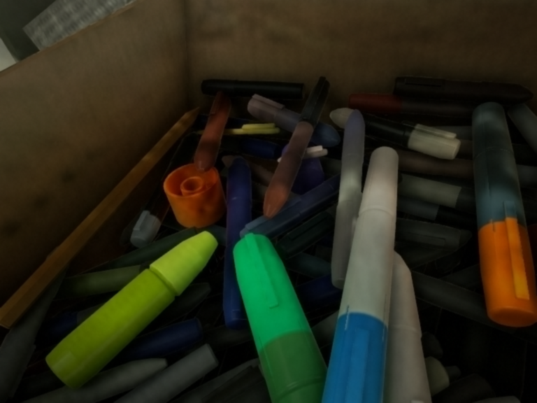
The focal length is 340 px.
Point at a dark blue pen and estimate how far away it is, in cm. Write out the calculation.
Position in the image: (326, 192)
Edge pixels: (288, 200), (300, 222)
Size in pixels = √((300 - 288)² + (222 - 200)²) = 25 px
Actual size ≈ 1.0 cm
Depth = focal length × actual size / size in pixels = 340 × 1.0 / 25 = 13.6 cm
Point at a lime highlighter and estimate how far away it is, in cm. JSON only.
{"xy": [103, 347], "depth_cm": 10.3}
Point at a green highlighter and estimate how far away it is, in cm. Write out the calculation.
Position in the image: (256, 263)
Edge pixels: (251, 327), (304, 312)
Size in pixels = √((304 - 251)² + (327 - 312)²) = 55 px
Actual size ≈ 1.7 cm
Depth = focal length × actual size / size in pixels = 340 × 1.7 / 55 = 10.5 cm
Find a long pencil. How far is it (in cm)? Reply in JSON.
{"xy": [31, 285], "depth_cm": 11.8}
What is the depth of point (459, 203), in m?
0.14
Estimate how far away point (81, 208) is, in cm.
15.5
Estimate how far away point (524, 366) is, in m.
0.11
